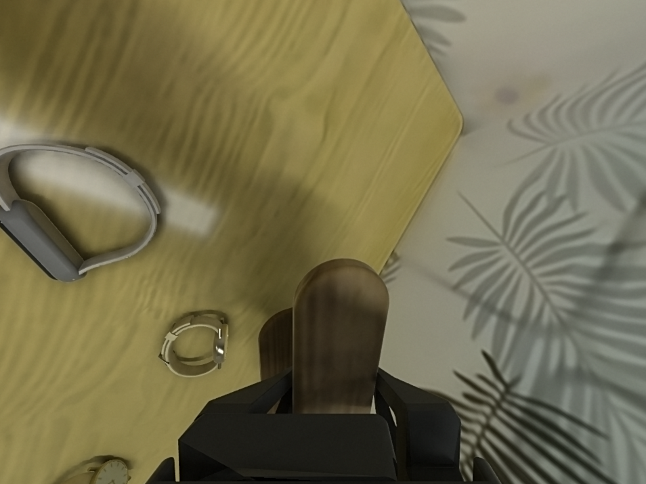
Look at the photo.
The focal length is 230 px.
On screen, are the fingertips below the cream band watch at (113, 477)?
no
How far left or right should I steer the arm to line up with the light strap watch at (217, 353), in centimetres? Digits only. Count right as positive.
-10
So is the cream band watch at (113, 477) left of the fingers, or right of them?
left
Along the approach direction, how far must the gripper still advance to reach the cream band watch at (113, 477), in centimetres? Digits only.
3
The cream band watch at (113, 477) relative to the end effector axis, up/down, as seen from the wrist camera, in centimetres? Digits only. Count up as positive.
-11
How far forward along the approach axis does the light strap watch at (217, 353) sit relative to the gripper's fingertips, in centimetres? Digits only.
3
